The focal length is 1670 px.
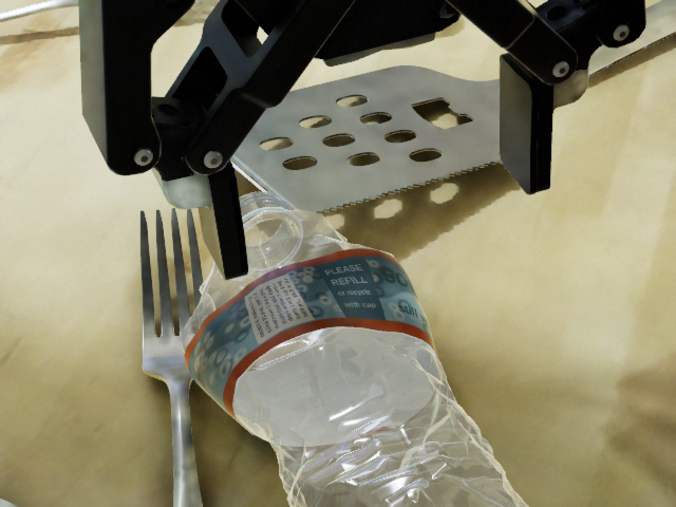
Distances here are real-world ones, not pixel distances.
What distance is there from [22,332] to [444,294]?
0.513 ft

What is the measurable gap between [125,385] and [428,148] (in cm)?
16.3

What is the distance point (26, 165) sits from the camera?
2.261 feet

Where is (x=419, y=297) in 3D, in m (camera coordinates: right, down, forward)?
(0.031, 0.016, 0.620)

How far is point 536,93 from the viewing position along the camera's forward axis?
17.94 inches

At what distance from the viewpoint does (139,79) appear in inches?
15.91

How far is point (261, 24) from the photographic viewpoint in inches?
16.34

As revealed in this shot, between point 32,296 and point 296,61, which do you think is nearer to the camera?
point 296,61

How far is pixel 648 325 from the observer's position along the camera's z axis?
0.605 m

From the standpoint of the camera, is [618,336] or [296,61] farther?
[618,336]

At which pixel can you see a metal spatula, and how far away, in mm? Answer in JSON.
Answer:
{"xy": [302, 193], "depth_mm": 629}

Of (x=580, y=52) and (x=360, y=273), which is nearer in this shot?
(x=580, y=52)

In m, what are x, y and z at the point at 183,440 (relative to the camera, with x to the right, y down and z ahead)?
(-0.051, 0.062, 0.547)

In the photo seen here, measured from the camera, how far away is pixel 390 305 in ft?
1.810

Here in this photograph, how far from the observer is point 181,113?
429 mm

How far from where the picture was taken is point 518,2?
42.9cm

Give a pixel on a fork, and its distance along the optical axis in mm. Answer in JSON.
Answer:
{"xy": [179, 380], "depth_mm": 568}

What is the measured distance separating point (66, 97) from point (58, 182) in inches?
2.36

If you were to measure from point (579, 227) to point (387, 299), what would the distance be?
125mm
